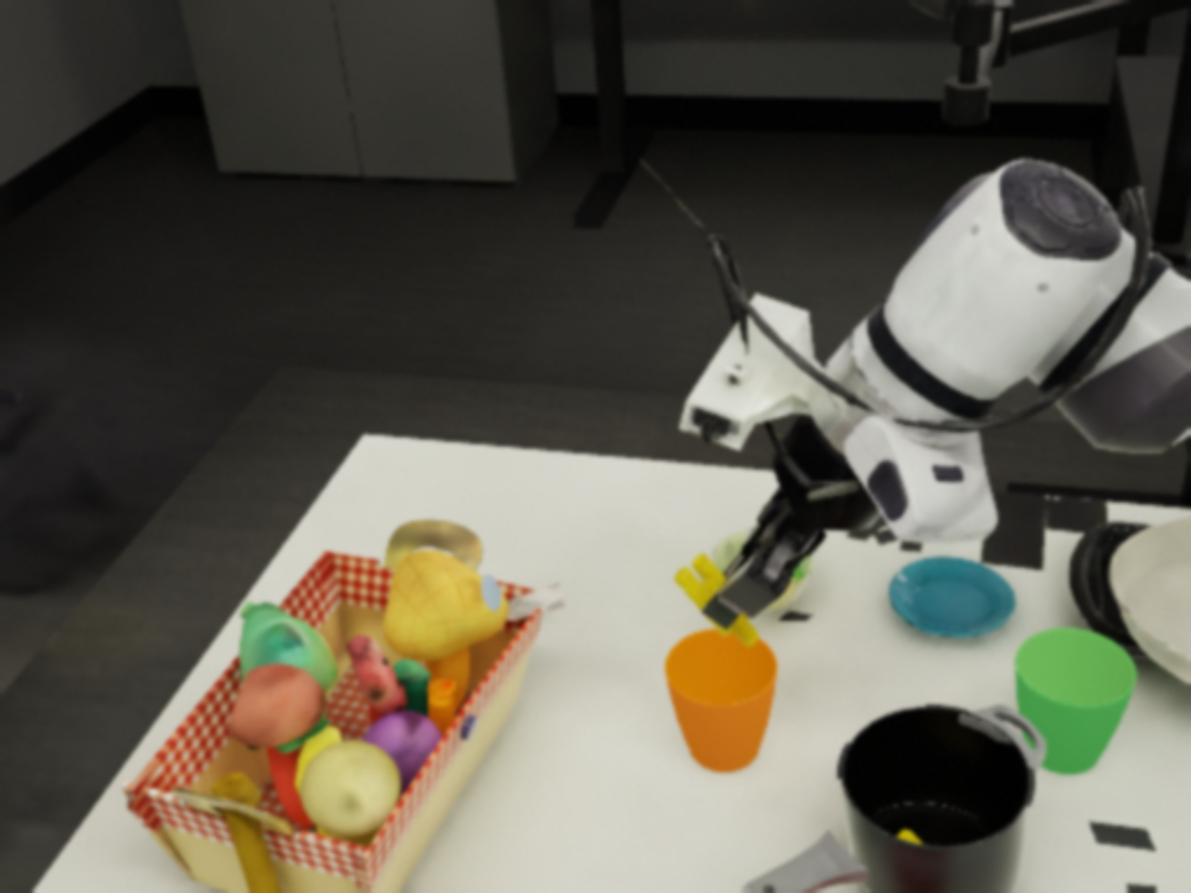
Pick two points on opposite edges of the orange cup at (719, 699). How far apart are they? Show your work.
Physical size ≈ 6.9 cm
Opposite edges: (669, 699), (771, 699)
Size in the image = 771 - 669 = 102 px
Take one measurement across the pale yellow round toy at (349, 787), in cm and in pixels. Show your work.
Physical size ≈ 5.9 cm
Opposite edges: (322, 829), (377, 746)
Size in the image = √((377 - 322)² + (829 - 746)²) = 100 px
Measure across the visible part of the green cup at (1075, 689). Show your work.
Physical size ≈ 9.9 cm
Opposite edges: (1075, 627), (1075, 774)
Size in the image = 774 - 627 = 147 px
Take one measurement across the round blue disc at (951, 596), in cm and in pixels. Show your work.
Physical size ≈ 9.8 cm
Opposite edges: (888, 596), (1013, 596)
Size in the image = 1013 - 888 = 125 px
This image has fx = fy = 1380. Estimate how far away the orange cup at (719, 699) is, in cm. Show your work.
Depth = focal length × physical size / size in the image = 1380 × 6.9 / 102 = 93.4 cm
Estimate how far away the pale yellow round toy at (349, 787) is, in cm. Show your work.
Depth = focal length × physical size / size in the image = 1380 × 5.9 / 100 = 81.4 cm
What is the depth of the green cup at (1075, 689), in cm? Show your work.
Depth = focal length × physical size / size in the image = 1380 × 9.9 / 147 = 92.9 cm
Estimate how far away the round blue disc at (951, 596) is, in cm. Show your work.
Depth = focal length × physical size / size in the image = 1380 × 9.8 / 125 = 108.2 cm
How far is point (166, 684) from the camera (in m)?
2.236
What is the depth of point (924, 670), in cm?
104.9
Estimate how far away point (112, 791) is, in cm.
100.4
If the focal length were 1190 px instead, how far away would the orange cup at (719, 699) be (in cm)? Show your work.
Depth = focal length × physical size / size in the image = 1190 × 6.9 / 102 = 80.5 cm
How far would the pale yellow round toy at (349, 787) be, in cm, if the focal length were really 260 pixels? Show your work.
Depth = focal length × physical size / size in the image = 260 × 5.9 / 100 = 15.3 cm
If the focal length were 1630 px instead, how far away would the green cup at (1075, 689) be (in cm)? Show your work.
Depth = focal length × physical size / size in the image = 1630 × 9.9 / 147 = 109.8 cm
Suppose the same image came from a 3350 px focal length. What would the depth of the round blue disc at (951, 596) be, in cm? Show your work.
Depth = focal length × physical size / size in the image = 3350 × 9.8 / 125 = 262.6 cm
